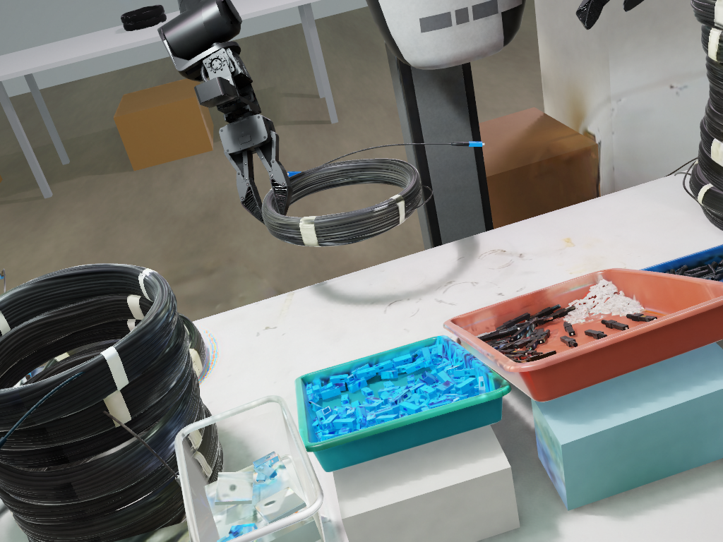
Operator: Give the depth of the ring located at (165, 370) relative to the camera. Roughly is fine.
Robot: 81 cm
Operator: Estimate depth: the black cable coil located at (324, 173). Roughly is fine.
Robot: 133 cm
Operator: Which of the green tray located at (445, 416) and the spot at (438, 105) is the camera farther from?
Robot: the spot at (438, 105)
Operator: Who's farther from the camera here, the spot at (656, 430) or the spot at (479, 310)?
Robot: the spot at (479, 310)
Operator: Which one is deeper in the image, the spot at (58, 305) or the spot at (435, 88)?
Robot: the spot at (435, 88)
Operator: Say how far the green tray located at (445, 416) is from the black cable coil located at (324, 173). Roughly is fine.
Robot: 67 cm
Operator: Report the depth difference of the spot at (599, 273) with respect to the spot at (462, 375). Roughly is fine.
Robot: 22 cm
